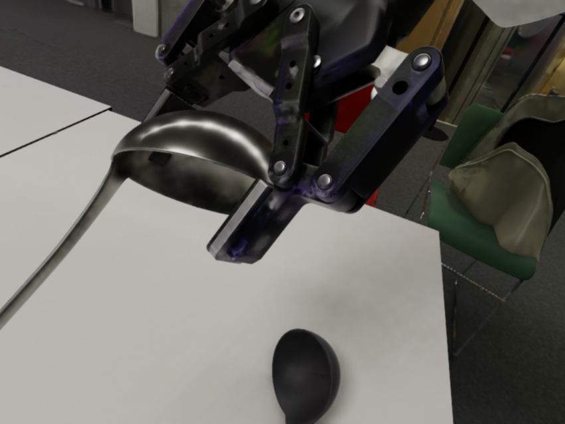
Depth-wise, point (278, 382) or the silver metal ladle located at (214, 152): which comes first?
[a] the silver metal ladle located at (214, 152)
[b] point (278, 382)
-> [a] the silver metal ladle located at (214, 152)
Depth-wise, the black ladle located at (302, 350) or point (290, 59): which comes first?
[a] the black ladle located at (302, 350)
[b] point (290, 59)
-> [b] point (290, 59)
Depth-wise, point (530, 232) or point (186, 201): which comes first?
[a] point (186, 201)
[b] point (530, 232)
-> [a] point (186, 201)
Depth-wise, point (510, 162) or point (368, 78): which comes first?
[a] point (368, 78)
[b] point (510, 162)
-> [a] point (368, 78)
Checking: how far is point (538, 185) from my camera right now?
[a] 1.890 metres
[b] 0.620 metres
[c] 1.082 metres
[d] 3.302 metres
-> [c] 1.082 metres
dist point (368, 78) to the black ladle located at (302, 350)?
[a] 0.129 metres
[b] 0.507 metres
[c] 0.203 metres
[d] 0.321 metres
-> [d] 0.321 metres
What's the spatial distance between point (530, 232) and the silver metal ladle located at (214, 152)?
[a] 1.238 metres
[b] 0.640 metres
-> [a] 1.238 metres
